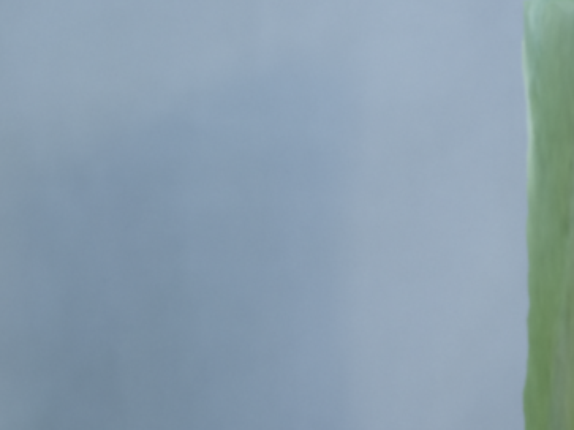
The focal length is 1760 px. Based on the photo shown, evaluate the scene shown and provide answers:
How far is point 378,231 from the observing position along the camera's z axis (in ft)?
0.919

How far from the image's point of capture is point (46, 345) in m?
0.247

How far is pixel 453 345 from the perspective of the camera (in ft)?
0.970

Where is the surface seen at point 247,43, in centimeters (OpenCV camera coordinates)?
(-0.6, -2.5, 25.8)

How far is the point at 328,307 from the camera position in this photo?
10.91 inches

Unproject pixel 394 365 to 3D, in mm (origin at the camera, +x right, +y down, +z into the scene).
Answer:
(18, 25, 288)

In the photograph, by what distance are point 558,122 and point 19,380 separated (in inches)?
3.78

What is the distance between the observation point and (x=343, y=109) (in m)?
0.271

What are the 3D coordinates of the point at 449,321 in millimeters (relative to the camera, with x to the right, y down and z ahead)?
(27, 18, 294)

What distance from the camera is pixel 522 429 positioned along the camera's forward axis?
0.310 metres

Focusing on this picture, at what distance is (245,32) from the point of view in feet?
0.843

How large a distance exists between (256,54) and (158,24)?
0.018 meters

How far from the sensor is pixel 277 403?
10.82 inches

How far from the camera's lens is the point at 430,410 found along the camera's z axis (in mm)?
296
